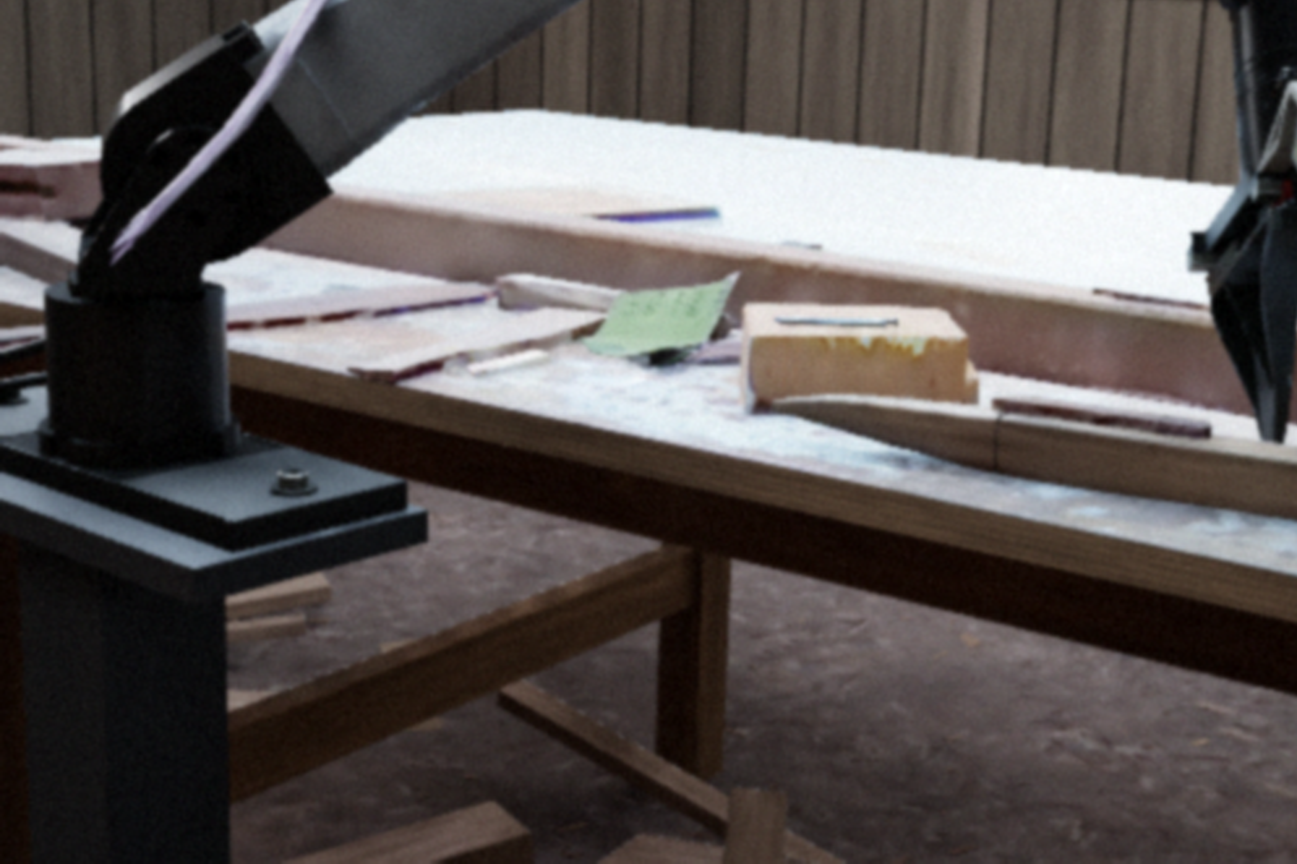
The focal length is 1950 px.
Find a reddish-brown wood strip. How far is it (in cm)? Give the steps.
Pixel: (1159, 421)
Edge pixels: (991, 400), (1210, 431)
Apparent size = √((1210 - 991)² + (431 - 400)²) = 221 px
Physical size ≈ 9.4 cm
Distance = focal length × physical size / apparent size = 1950 × 9.4 / 221 = 82.9 cm
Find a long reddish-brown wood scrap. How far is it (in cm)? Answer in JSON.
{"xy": [390, 306], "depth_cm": 109.3}
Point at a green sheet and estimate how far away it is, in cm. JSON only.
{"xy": [648, 309], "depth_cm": 107.2}
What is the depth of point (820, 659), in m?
2.748
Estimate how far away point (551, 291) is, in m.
1.112
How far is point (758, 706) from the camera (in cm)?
256.3
